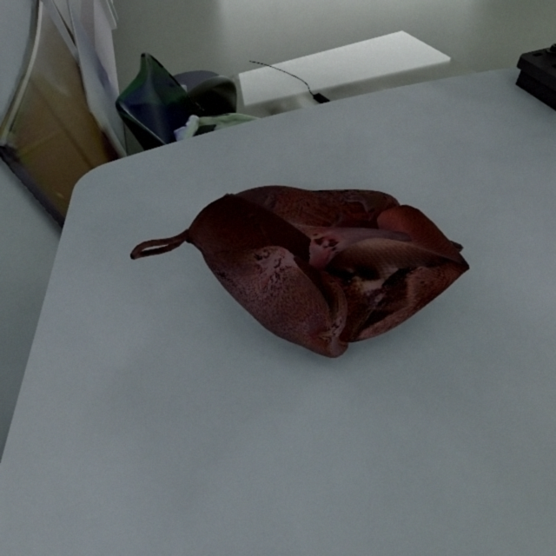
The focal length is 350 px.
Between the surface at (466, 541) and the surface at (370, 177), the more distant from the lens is the surface at (370, 177).
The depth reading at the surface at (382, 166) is 13.0 inches.
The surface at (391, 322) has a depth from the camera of 7.5 inches.
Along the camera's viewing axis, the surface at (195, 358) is 9.0 inches out.
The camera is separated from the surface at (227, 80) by 61.4 inches.
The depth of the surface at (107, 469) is 7.6 inches.
